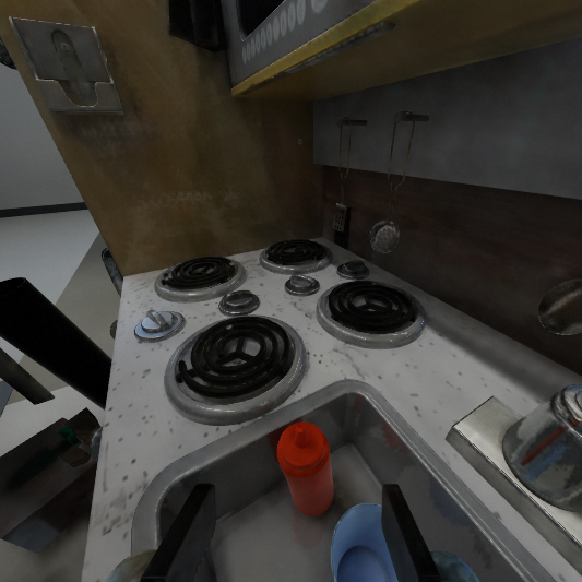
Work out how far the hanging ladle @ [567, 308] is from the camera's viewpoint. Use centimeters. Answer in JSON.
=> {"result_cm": 15.8}
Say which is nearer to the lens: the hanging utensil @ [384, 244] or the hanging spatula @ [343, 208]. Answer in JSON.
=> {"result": "hanging utensil"}
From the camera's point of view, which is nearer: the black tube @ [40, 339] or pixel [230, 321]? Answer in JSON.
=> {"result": "pixel [230, 321]"}
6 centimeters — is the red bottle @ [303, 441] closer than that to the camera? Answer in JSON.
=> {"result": false}
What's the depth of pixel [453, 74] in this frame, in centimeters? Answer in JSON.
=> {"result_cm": 22.9}
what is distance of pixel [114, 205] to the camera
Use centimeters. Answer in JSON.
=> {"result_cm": 39.2}
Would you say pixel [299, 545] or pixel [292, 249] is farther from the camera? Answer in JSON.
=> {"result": "pixel [292, 249]"}
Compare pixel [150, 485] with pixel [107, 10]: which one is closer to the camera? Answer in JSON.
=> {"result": "pixel [150, 485]"}
